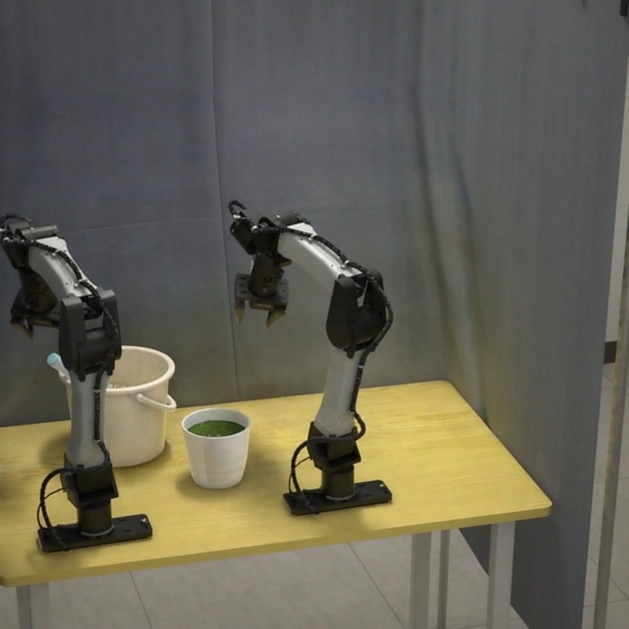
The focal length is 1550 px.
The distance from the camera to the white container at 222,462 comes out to 2.9 m.
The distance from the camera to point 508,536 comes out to 3.0 m.
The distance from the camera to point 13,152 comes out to 3.0 m.
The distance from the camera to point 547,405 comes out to 2.9 m.
